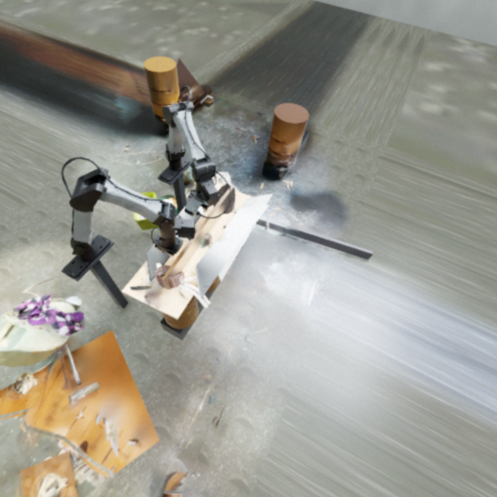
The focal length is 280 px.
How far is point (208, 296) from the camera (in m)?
1.59
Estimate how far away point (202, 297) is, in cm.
105.8
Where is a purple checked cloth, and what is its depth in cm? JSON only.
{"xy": [44, 309], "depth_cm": 132.3}
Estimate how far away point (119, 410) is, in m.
1.30
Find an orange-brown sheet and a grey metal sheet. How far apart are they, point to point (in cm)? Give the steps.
Orange-brown sheet: at (111, 420), depth ≈ 127.8 cm
Grey metal sheet: at (223, 248), depth ≈ 116.4 cm
Offset in the image plane ≈ 92.8 cm
Depth offset = 127.8 - 116.4 = 11.4 cm
Distance = sqrt(offset in the image plane^2 + depth offset^2) = sqrt(92.8^2 + 11.4^2) = 93.5 cm
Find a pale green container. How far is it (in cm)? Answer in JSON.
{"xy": [13, 335], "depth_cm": 118.5}
